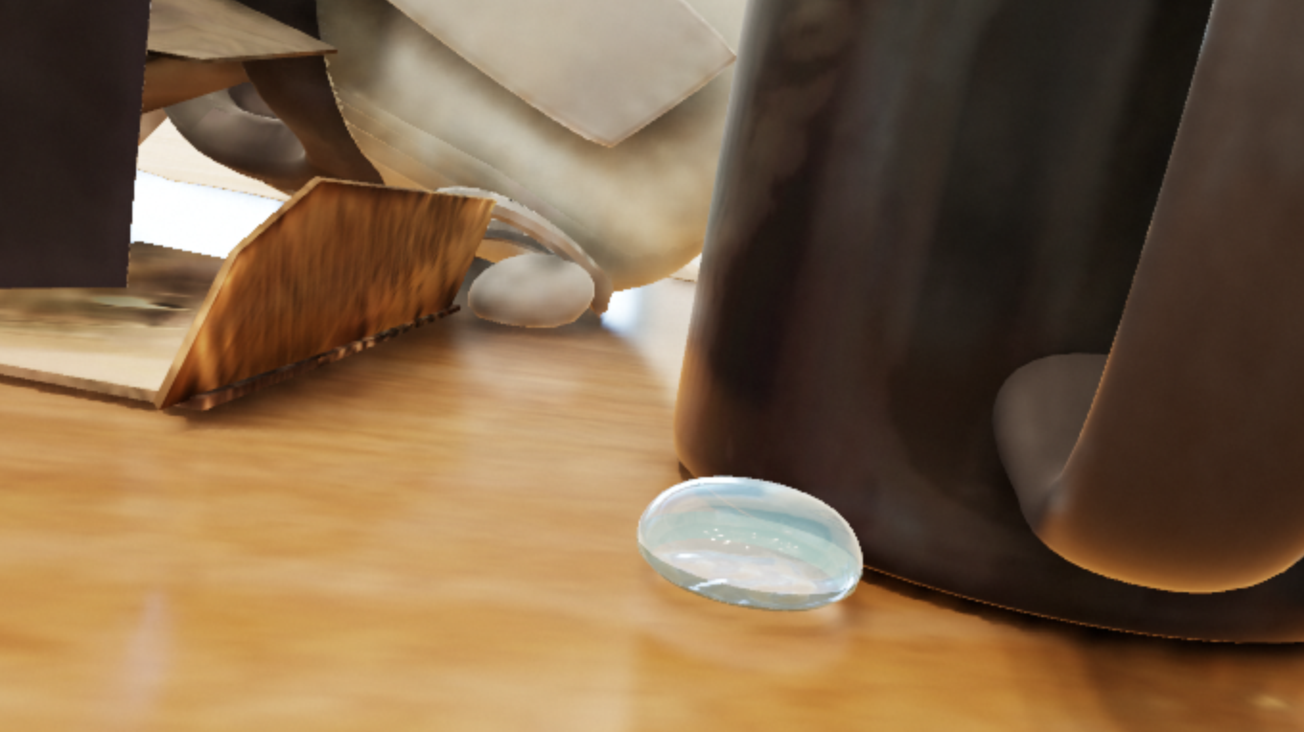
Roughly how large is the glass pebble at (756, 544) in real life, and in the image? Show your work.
Physical size ≈ 1.9 cm
Edges: (638, 521), (862, 565)
Size in the image = √((862 − 638)² + (565 − 521)²) = 228 px
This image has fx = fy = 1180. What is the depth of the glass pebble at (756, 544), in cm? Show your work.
Distance = focal length × physical size / size in the image = 1180 × 1.9 / 228 = 9.8 cm
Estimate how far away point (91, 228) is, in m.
0.142
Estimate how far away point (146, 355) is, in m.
0.141
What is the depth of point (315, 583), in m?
0.089
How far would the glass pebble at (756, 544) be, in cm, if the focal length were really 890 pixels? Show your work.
Distance = focal length × physical size / size in the image = 890 × 1.9 / 228 = 7.4 cm
